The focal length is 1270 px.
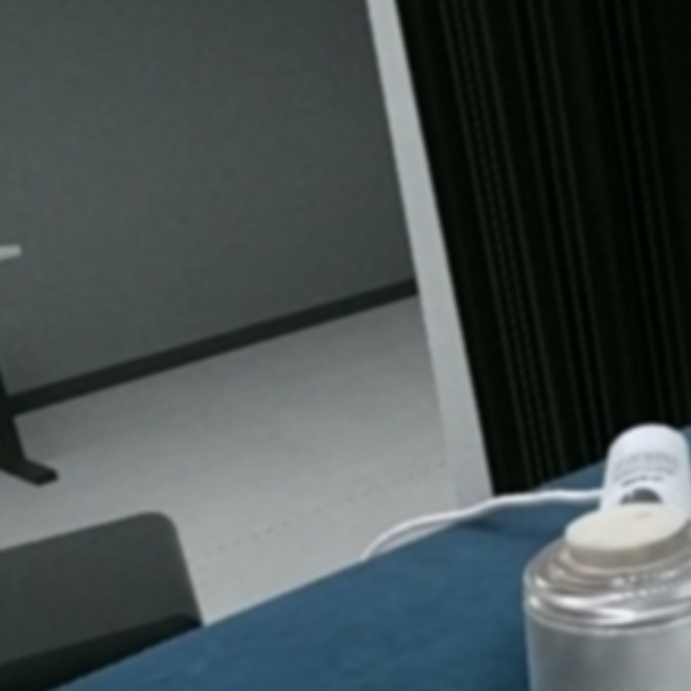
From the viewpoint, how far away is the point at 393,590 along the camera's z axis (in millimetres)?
590

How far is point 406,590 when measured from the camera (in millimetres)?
586

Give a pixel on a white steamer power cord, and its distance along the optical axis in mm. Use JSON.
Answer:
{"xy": [481, 508], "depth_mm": 646}

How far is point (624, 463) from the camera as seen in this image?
0.41 metres

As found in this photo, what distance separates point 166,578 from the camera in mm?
1296

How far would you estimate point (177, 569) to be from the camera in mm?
1335

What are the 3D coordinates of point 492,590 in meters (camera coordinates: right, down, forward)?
(0.066, 0.111, 0.564)

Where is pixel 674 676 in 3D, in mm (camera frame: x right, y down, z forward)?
(76, 77, 286)

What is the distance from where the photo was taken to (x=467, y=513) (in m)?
0.66

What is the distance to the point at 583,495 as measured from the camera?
578 millimetres

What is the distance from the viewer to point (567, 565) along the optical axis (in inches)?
12.14
